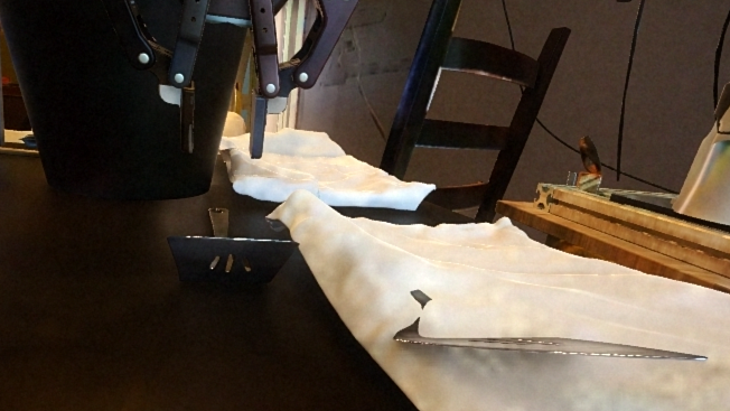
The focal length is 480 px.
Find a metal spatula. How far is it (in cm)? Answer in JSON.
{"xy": [185, 255], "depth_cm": 21.7}
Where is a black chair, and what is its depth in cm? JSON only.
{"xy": [512, 63], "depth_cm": 86.7}
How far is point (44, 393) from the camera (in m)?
0.17
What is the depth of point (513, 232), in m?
0.45
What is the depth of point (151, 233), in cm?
37.0
